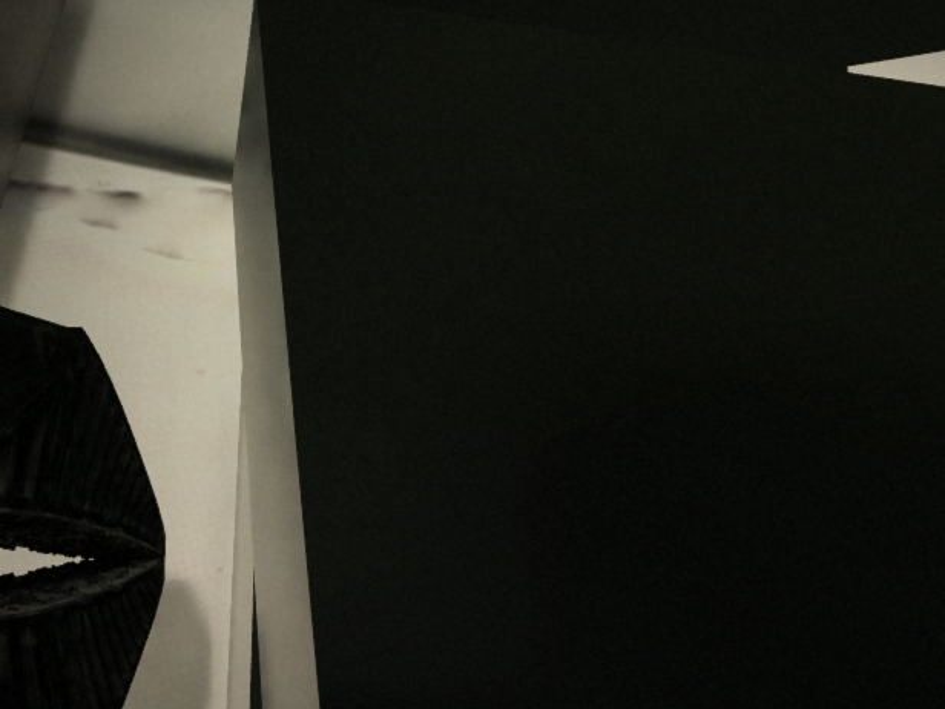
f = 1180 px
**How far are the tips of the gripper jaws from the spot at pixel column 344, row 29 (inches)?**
I'd put it at 4.7 inches.

